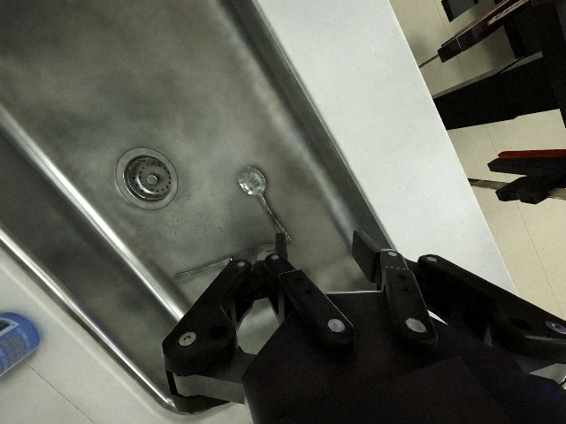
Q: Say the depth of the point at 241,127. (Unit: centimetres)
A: It's roughly 35.2 centimetres from the lens.
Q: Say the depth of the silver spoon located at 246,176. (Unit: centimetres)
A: It's roughly 36.4 centimetres from the lens.
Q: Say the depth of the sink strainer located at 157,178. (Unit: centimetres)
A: It's roughly 41.5 centimetres from the lens.
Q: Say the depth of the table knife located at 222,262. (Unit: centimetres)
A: It's roughly 41.2 centimetres from the lens.
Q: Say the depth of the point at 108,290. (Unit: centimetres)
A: It's roughly 35.1 centimetres from the lens.
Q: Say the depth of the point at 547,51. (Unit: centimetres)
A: It's roughly 20.7 centimetres from the lens.
